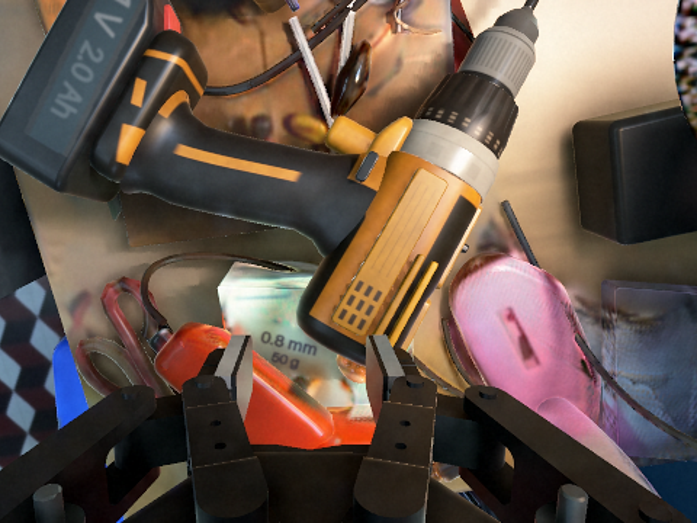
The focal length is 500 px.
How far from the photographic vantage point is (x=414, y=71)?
28.4 cm

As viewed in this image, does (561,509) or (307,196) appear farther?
(307,196)

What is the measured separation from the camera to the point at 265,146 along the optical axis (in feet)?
0.773

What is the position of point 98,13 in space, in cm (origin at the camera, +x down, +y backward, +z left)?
(-10.4, -20.4, 10.6)

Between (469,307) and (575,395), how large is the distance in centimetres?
9.7

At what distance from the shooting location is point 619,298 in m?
0.333

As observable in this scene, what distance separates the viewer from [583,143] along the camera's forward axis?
308mm

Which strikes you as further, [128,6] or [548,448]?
[128,6]

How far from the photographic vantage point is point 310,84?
0.927ft

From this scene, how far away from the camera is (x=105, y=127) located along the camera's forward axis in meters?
0.213

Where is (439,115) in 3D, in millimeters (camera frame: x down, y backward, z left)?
(-67, -236, -41)

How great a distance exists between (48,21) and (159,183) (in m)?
0.145

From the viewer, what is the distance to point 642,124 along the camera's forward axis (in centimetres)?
27.5

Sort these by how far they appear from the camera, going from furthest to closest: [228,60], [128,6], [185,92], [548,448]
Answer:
1. [228,60]
2. [185,92]
3. [128,6]
4. [548,448]

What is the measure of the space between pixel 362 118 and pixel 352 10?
56mm

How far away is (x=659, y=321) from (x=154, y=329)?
1.084 ft

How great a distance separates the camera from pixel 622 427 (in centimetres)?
35.6

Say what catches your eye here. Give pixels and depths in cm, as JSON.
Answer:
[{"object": "dark brown cable", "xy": [206, 254], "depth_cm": 30.1}, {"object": "black cable", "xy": [237, 90], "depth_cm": 27.5}]
